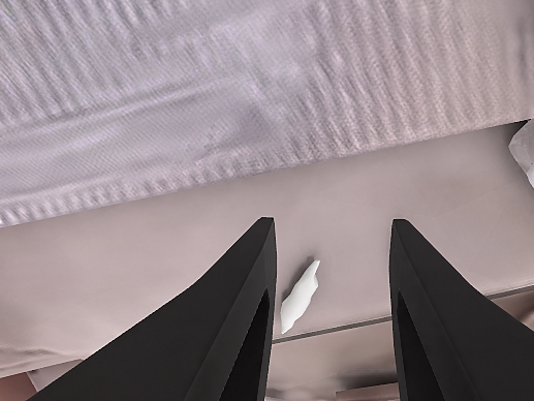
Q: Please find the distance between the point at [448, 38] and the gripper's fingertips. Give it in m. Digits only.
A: 0.058
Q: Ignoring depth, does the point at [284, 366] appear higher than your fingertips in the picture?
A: no
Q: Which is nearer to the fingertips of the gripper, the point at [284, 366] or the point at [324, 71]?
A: point at [324, 71]
